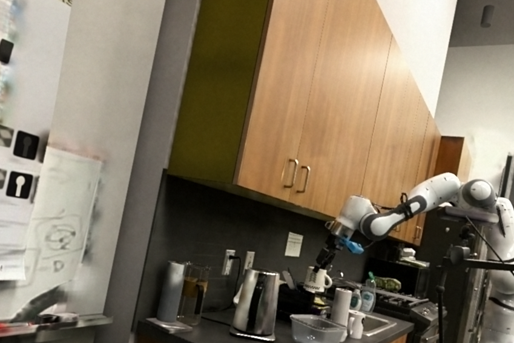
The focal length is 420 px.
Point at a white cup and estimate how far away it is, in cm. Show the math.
Position in the image: (313, 285)
Endpoints: (306, 276), (331, 283)
Size in pixels = √((331 - 306)² + (283 - 276)²) = 26 px
Actual size ≈ 10.2 cm
Depth = focal length · actual size / size in pixels = 420 · 10.2 / 26 = 164.8 cm
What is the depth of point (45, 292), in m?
1.280
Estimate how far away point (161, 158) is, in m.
1.428
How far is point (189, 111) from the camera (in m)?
1.398
